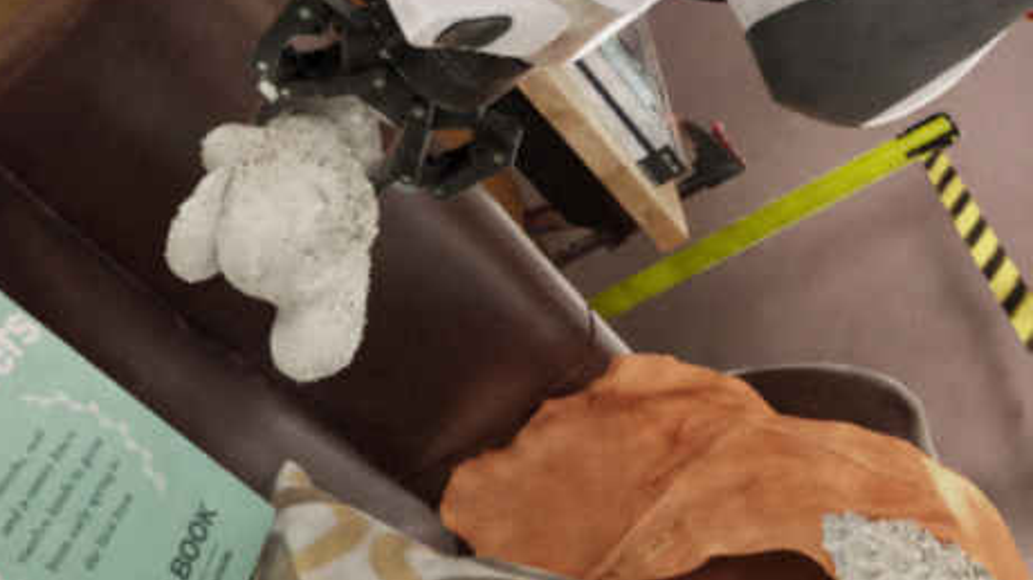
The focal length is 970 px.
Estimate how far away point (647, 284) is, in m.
2.278
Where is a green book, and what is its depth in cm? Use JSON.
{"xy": [32, 470], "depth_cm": 51.1}
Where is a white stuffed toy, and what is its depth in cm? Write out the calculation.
Pixel: (299, 187)
Edges: (173, 222), (370, 245)
Size in the image = √((370 − 173)² + (245 − 222)²) = 198 px
Real size ≈ 9.1 cm
Distance from the camera = focal length × real size ÷ size in the image = 970 × 9.1 ÷ 198 = 44.6 cm
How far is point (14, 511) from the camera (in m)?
0.491
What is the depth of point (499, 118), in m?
0.516
